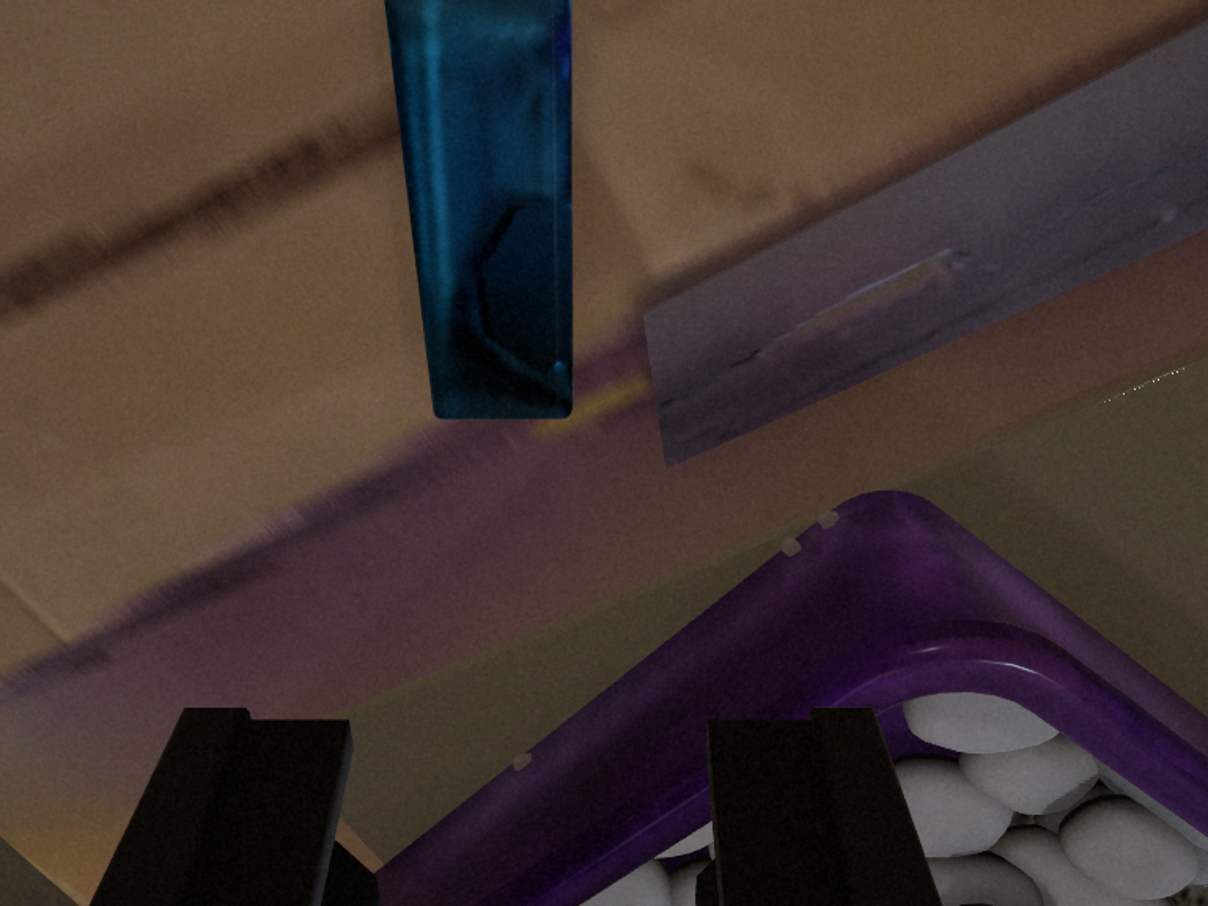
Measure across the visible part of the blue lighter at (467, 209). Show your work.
Actual size: about 2.2 cm
Opposite edges: (409, 210), (572, 209)
Apparent size = sqrt((572 - 409)^2 + (210 - 209)^2) = 163 px
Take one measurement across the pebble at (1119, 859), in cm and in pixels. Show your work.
Actual size: about 1.8 cm
Opposite edges: (1099, 886), (1154, 814)
Apparent size = sqrt((1154 - 1099)^2 + (886 - 814)^2) = 91 px
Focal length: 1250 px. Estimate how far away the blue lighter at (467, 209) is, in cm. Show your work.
Distance from the camera = focal length * actual size / apparent size = 1250 * 2.2 / 163 = 16.9 cm
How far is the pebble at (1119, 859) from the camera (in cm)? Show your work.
Distance from the camera = focal length * actual size / apparent size = 1250 * 1.8 / 91 = 24.7 cm
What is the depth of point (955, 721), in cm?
22.5
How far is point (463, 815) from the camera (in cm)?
25.4
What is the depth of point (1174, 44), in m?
0.167
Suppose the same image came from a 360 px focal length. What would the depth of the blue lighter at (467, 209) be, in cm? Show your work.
Distance from the camera = focal length * actual size / apparent size = 360 * 2.2 / 163 = 4.9 cm
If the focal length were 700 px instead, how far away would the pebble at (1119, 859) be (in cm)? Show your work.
Distance from the camera = focal length * actual size / apparent size = 700 * 1.8 / 91 = 13.8 cm
